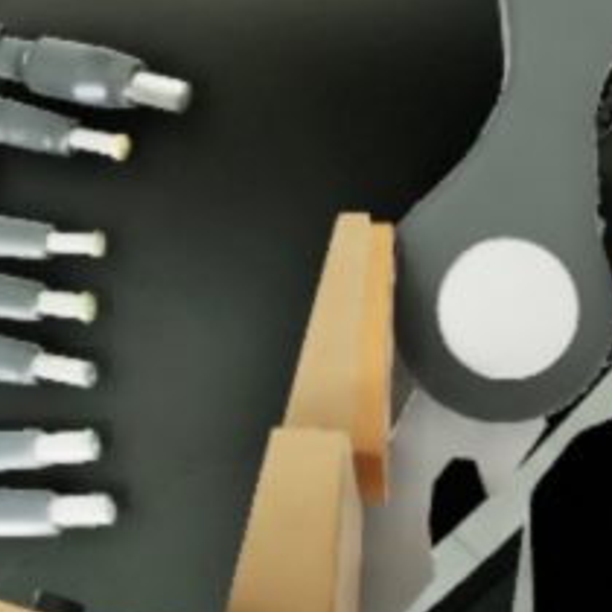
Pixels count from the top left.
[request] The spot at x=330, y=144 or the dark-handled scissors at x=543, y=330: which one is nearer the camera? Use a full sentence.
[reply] Of the spot at x=330, y=144 and the dark-handled scissors at x=543, y=330, the lower depth value goes to the dark-handled scissors at x=543, y=330.
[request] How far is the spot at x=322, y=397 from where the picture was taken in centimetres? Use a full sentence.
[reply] Seen from the camera, the spot at x=322, y=397 lies at a depth of 6.8 cm.
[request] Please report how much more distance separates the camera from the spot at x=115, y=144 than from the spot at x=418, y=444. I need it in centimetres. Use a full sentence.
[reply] The extra depth of the spot at x=115, y=144 over the spot at x=418, y=444 is 4.4 cm.
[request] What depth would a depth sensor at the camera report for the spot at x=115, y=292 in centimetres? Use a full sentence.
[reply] From where the picture was taken, the spot at x=115, y=292 is about 13.6 cm away.
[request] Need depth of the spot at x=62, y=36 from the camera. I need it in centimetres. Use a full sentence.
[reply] By my estimate, the spot at x=62, y=36 is 14.4 cm from the camera.
